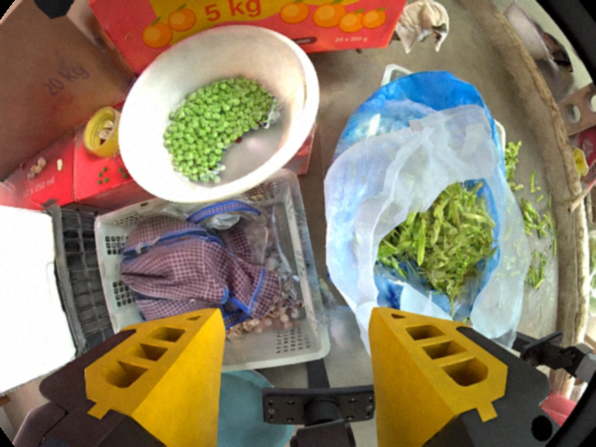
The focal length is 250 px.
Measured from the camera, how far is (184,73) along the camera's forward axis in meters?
0.32

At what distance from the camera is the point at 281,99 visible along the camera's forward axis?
1.183 feet

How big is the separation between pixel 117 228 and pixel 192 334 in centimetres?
57.6

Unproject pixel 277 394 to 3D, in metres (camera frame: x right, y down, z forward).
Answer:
(-0.035, 0.298, 0.362)

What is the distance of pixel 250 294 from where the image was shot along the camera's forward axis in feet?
1.42

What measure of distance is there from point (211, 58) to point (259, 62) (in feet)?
0.26

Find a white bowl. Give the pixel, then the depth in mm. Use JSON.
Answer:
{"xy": [280, 76], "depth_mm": 325}

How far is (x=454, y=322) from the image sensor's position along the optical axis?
0.209 ft

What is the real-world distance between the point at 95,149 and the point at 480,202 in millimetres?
750

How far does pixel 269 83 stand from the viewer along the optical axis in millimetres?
358

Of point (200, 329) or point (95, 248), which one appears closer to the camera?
point (200, 329)

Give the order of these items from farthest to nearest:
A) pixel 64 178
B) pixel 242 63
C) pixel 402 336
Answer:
pixel 64 178 > pixel 242 63 > pixel 402 336

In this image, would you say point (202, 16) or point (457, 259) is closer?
point (202, 16)

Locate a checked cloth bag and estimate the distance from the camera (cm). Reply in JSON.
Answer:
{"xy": [196, 261], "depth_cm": 37.5}

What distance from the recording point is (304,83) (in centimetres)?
26.7

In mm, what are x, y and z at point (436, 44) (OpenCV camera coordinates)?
(330, -427, 419)

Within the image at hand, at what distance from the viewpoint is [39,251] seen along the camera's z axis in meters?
0.28

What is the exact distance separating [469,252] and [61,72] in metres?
0.83

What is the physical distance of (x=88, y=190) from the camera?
0.36 m
